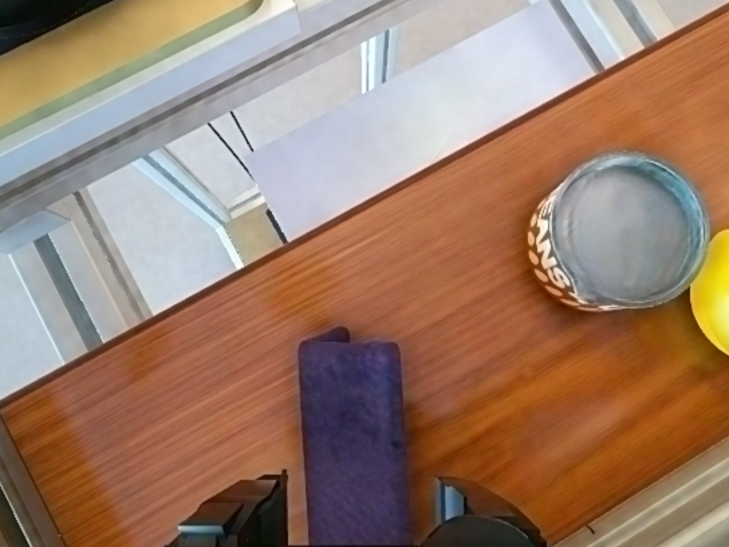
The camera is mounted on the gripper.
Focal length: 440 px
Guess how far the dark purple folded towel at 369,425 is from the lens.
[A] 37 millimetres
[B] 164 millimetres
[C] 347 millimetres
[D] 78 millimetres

[B] 164 millimetres

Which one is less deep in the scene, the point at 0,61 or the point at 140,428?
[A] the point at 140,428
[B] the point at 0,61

[B] the point at 0,61

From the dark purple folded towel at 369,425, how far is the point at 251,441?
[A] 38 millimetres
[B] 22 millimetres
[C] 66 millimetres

[C] 66 millimetres

